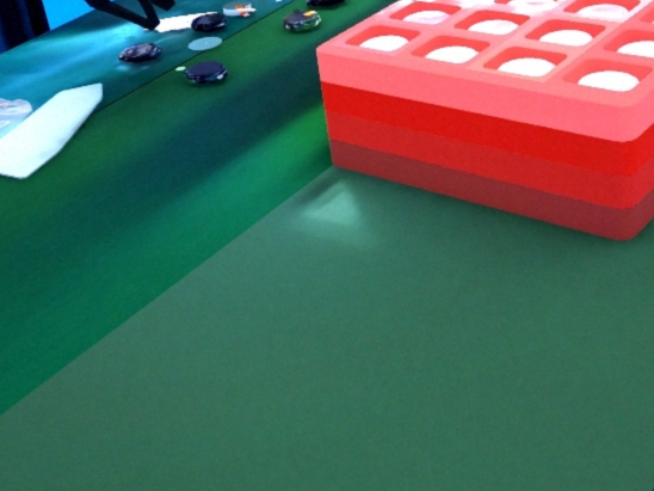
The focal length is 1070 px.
distant one of the red tray @ (518, 194), the white sheet @ (14, 155):
the white sheet
which farther the point at (55, 271) or the point at (362, 18):
the point at (362, 18)
the point at (165, 55) camera depth:
134 centimetres
